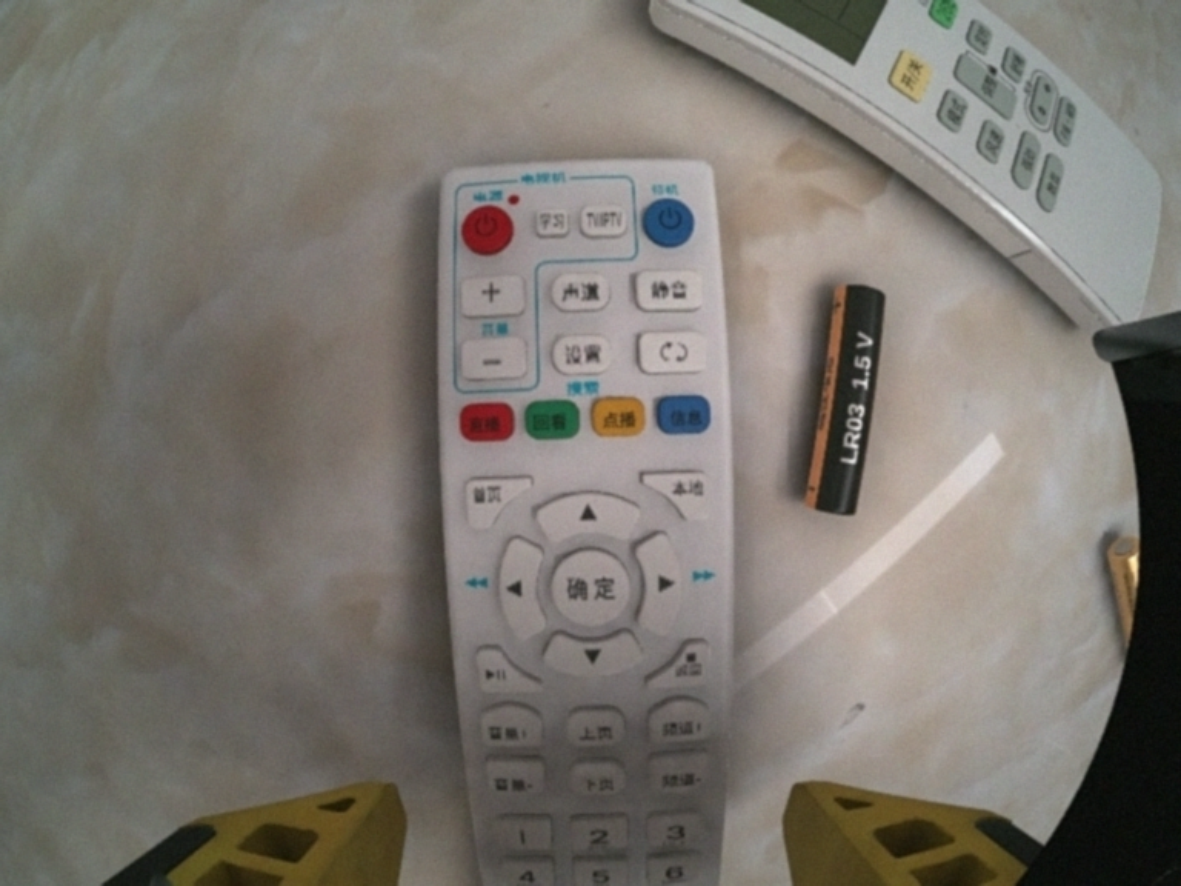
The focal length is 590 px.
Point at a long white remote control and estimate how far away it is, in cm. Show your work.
Location: (600, 757)
Endpoints: (443, 529), (733, 519)
Apparent size = sqrt((733 - 443)^2 + (529 - 519)^2) = 290 px
True size ≈ 4.7 cm
Distance from the camera = focal length * true size / apparent size = 590 * 4.7 / 290 = 9.6 cm
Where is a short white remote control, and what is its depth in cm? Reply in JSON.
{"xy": [1098, 214], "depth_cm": 9.0}
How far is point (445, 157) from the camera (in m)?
0.11
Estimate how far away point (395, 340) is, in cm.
11.0
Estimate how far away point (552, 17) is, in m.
0.11
